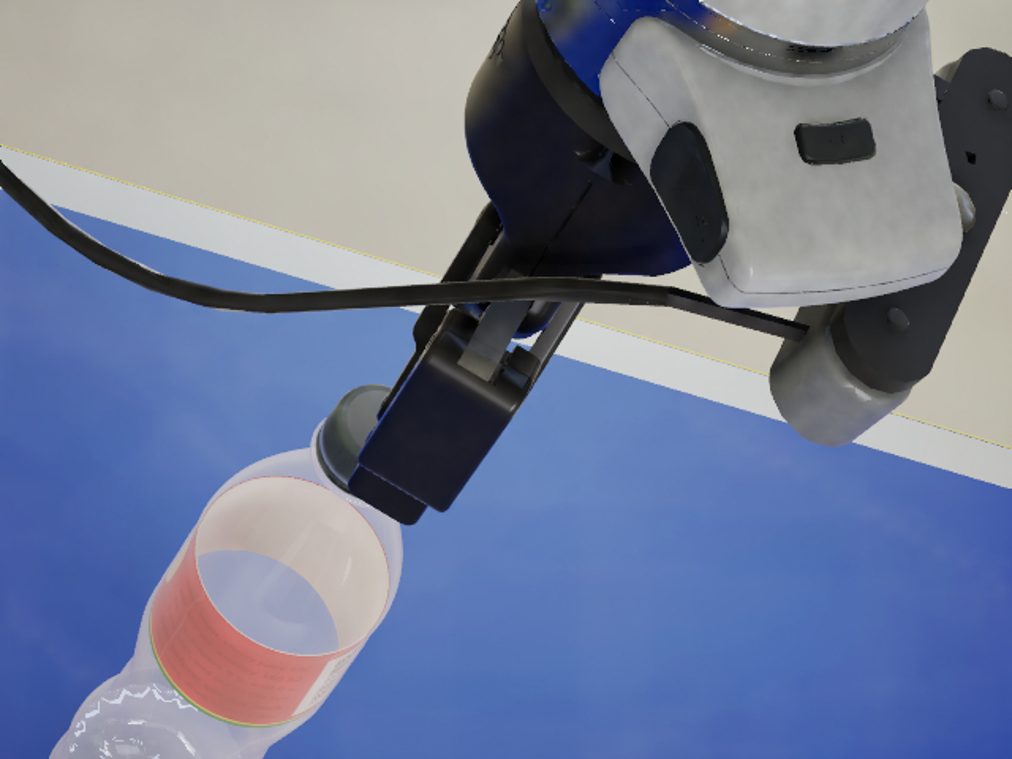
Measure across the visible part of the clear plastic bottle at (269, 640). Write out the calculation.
Actual size ≈ 6.2 cm
Endpoints: (163, 574), (336, 682)
Size in the image = √((336 - 163)² + (682 - 574)²) = 204 px
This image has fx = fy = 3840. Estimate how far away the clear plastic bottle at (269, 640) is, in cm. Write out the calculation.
Distance from the camera = focal length × actual size / size in the image = 3840 × 6.2 / 204 = 116.7 cm
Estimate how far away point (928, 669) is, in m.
1.43
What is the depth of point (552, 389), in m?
1.44
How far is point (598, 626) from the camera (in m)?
1.39
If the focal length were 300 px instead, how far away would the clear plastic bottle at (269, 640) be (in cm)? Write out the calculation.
Distance from the camera = focal length × actual size / size in the image = 300 × 6.2 / 204 = 9.1 cm
